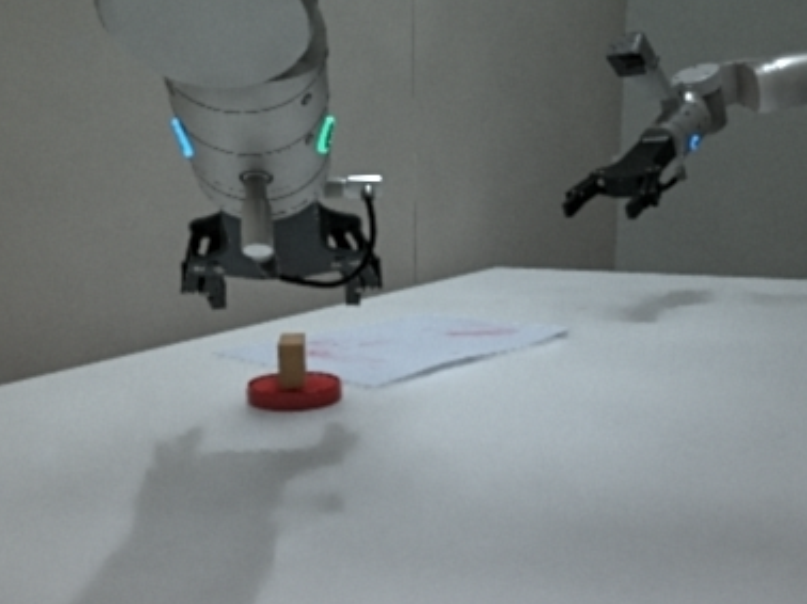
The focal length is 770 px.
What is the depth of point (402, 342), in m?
0.729
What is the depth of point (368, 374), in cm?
59.6
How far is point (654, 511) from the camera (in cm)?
34.1
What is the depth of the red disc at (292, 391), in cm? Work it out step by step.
Physical span ≈ 6.4 cm
Endpoints: (246, 391), (343, 391)
Apparent span = 343 − 246 = 97 px
Distance from the camera = focal length × physical span ÷ apparent span = 770 × 6.4 ÷ 97 = 50.8 cm
